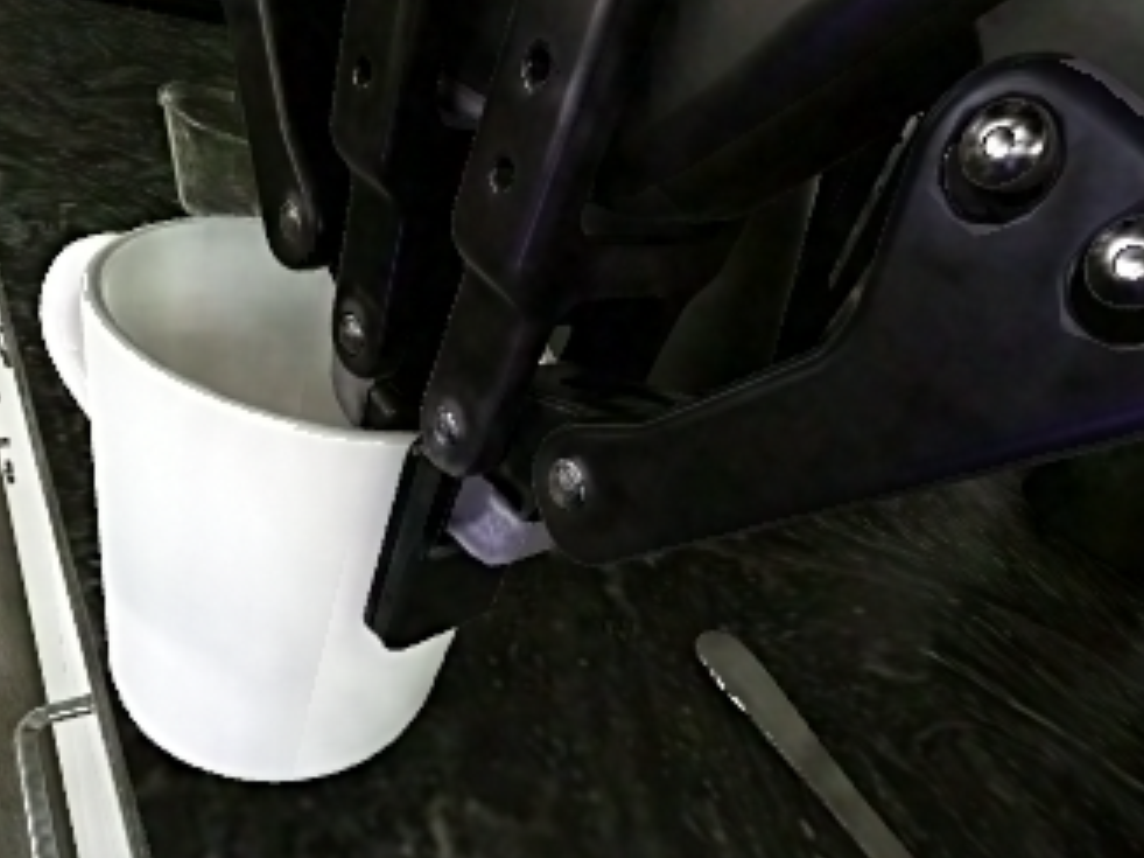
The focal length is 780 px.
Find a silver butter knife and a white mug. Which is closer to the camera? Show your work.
Silver butter knife: pixel (792, 730), depth ≈ 22.1 cm
White mug: pixel (246, 604), depth ≈ 11.6 cm
Depths: 11.6 < 22.1
Closer: white mug
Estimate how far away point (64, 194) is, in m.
0.377
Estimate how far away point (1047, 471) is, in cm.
38.1
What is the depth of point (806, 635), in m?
0.262
